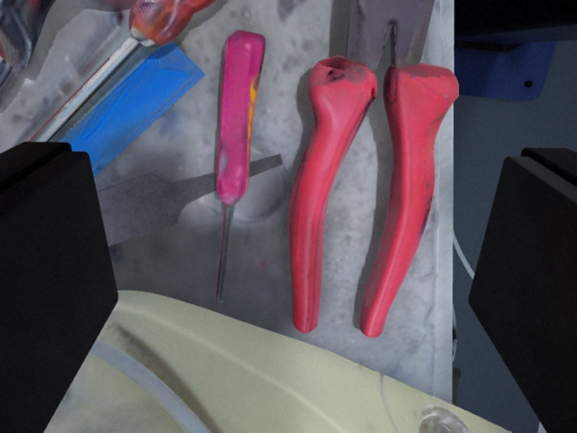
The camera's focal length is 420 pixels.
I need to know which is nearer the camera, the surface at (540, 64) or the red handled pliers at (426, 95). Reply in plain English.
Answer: The red handled pliers at (426, 95) is in front.
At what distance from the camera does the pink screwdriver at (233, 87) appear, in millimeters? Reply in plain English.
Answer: Roughly 180 mm from the viewpoint.
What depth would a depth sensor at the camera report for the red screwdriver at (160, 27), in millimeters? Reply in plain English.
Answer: Around 162 mm.
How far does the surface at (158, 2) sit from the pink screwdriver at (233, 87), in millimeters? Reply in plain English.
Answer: About 42 mm, straight-line.
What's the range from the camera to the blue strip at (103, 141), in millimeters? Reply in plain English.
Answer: Roughly 202 mm.
